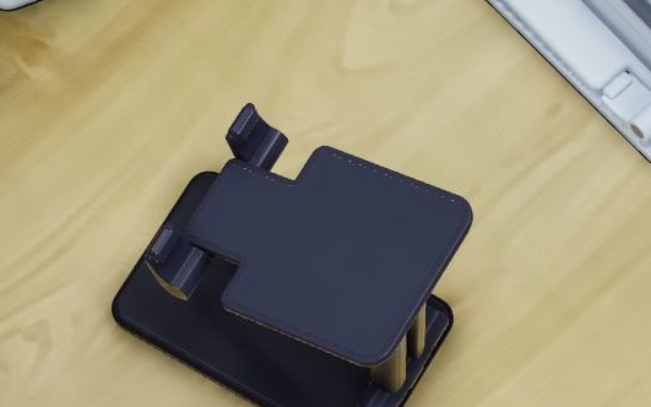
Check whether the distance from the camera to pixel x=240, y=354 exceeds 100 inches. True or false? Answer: False
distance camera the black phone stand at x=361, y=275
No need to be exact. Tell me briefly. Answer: The black phone stand at x=361, y=275 has a depth from the camera of 45 inches.
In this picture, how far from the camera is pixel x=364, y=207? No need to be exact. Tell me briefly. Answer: From the viewpoint of this photo, pixel x=364, y=207 is 45 inches away.
